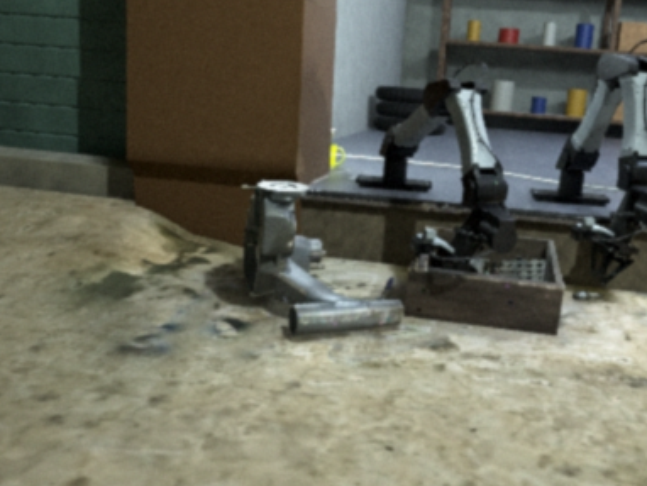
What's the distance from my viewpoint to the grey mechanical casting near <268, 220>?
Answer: Looks like 1.21 m.
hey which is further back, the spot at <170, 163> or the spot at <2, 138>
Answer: That would be the spot at <2, 138>.
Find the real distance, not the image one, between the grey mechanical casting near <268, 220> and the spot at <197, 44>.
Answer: About 0.59 m apart.
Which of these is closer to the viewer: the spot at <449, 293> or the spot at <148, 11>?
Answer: The spot at <449, 293> is nearer the lens.
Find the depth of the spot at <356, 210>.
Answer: Approximately 1.60 m.
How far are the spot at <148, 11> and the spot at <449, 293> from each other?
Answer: Roughly 0.98 m.
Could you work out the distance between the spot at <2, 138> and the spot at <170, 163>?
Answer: I get 0.63 m.
